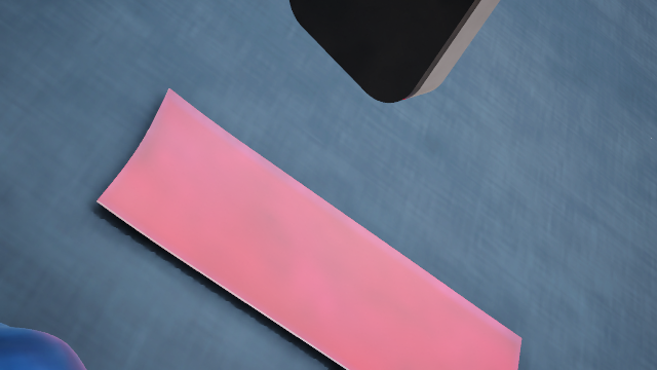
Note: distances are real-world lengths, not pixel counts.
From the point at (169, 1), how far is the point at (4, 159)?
8.2 cm
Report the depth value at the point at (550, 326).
31.4 cm
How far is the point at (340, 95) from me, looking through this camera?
32.1 cm
